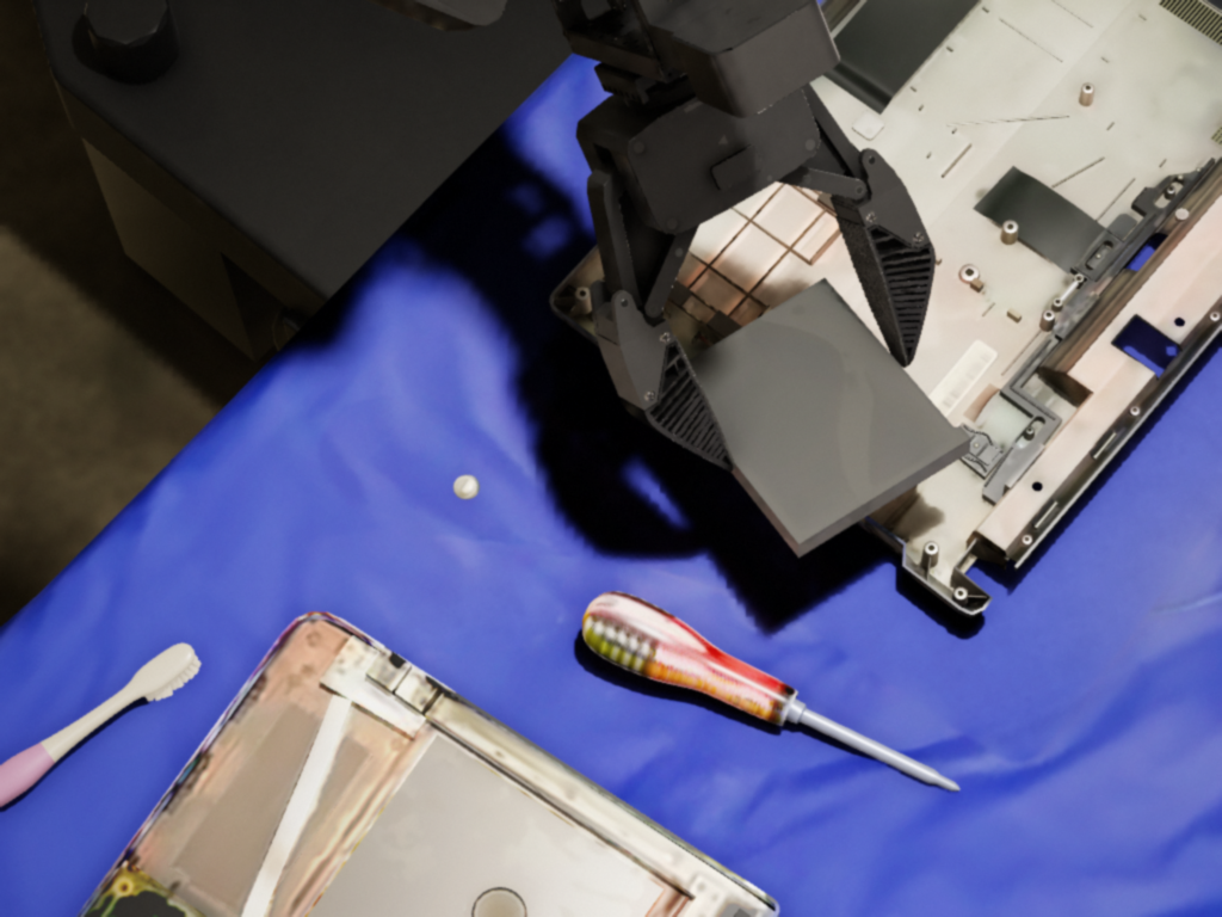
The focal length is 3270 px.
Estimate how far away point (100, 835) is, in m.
1.39
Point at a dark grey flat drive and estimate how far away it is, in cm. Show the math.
Pixel: (777, 405)
Edge pixels: (735, 464), (898, 363)
Size in the image = √((898 - 735)² + (464 - 363)²) = 192 px
Actual size ≈ 8.4 cm
Depth = focal length × actual size / size in the image = 3270 × 8.4 / 192 = 143.1 cm
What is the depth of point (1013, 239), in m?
1.48
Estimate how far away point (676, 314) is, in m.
1.47
